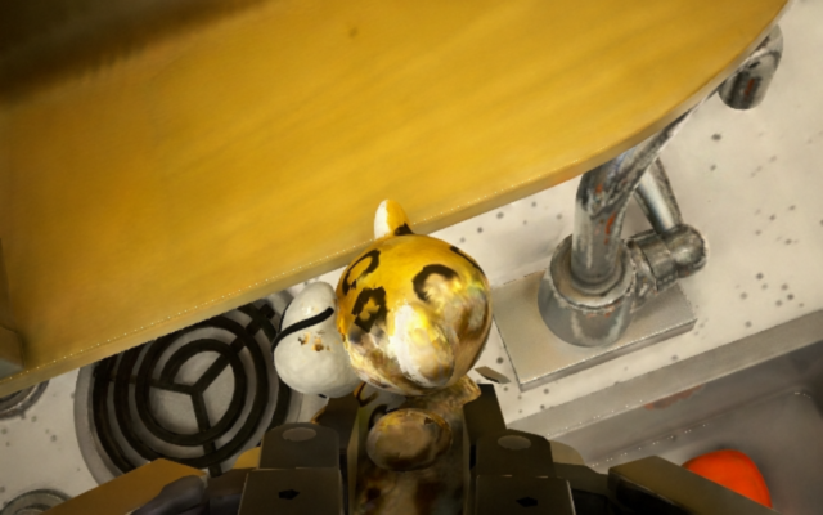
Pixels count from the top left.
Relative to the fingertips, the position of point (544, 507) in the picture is lower.
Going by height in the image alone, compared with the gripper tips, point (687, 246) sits higher.
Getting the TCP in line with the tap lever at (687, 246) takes 123 millimetres to the right and 2 millimetres up.
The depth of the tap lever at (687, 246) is 401 millimetres.
